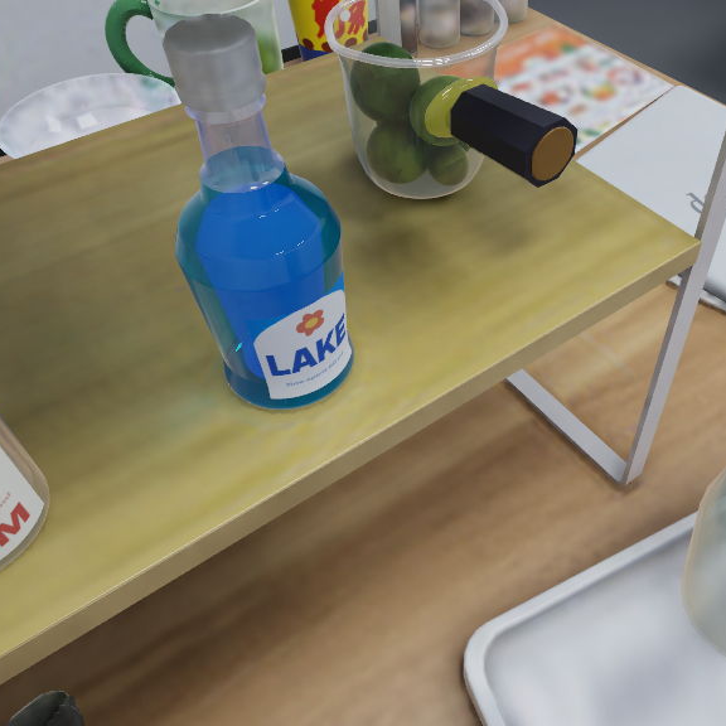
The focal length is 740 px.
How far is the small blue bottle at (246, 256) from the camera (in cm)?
18.2
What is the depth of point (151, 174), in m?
0.298
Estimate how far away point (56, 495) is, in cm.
19.9
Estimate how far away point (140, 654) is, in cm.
33.9
